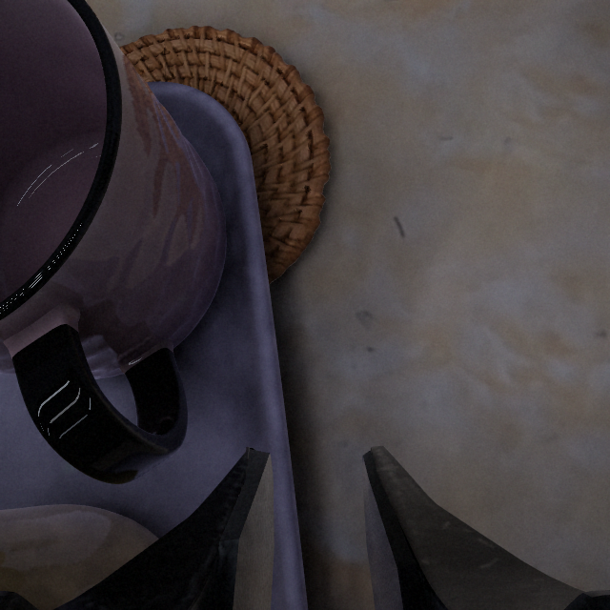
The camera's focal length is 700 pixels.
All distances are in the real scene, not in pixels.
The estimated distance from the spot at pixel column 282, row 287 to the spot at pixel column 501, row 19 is 11.3 cm.
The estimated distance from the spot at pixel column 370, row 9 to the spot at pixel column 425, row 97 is 4.0 cm.
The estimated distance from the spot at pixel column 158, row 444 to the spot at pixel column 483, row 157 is 13.6 cm.
